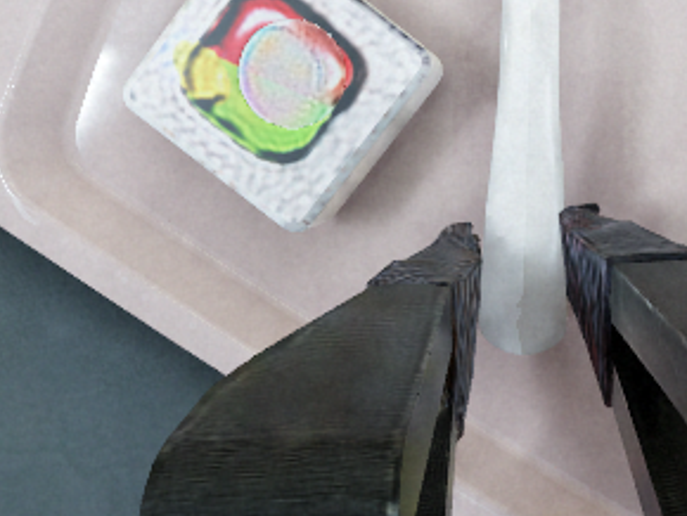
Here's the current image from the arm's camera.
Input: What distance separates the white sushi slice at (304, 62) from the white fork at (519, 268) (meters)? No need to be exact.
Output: Best guess: 0.05 meters.
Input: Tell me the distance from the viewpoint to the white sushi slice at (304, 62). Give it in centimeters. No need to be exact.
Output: That's 15 centimeters.
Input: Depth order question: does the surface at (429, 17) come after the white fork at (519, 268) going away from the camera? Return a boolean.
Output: True
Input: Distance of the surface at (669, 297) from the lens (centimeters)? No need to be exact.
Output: The surface at (669, 297) sits about 10 centimeters away.
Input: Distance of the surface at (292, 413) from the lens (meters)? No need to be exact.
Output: Estimated at 0.09 meters.
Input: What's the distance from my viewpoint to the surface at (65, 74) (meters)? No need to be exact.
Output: The camera is 0.18 meters from the surface at (65, 74).
